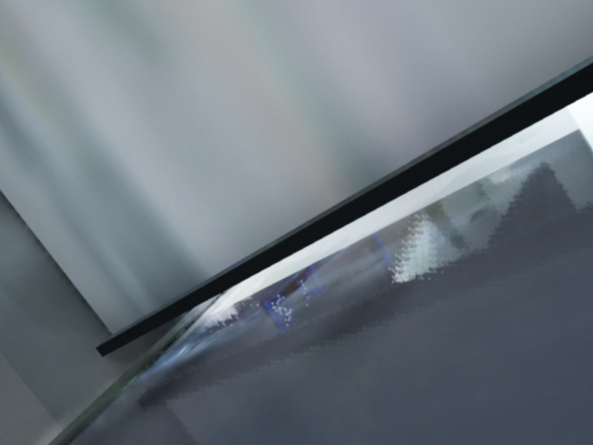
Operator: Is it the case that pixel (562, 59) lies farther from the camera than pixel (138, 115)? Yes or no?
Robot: no
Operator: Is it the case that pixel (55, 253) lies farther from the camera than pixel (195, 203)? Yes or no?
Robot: yes
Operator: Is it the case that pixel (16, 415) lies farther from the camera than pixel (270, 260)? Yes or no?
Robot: yes
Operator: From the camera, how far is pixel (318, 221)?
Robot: approx. 801 millimetres
